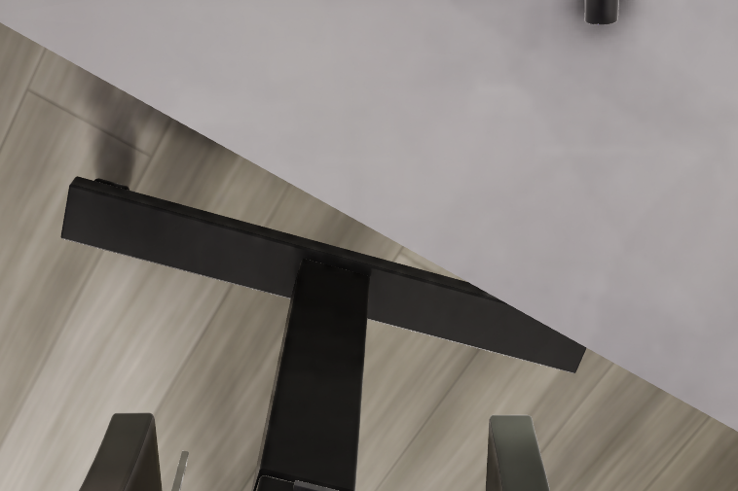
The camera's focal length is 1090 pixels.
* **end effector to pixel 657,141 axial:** 15.5 centimetres.
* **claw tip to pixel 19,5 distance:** 19.3 centimetres.
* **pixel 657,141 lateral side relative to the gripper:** Right.
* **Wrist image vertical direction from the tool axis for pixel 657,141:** Up.
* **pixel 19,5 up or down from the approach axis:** Up.
